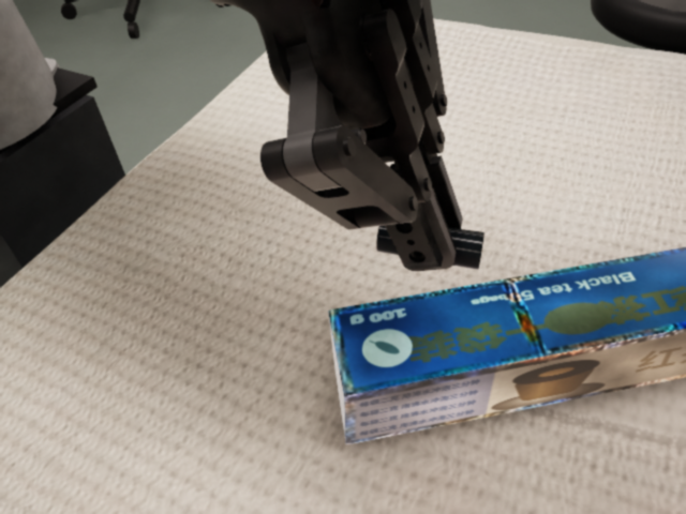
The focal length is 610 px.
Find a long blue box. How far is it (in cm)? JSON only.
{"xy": [483, 357], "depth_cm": 27.7}
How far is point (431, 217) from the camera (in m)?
0.231
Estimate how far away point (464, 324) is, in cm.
29.0
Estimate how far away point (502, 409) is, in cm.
30.5
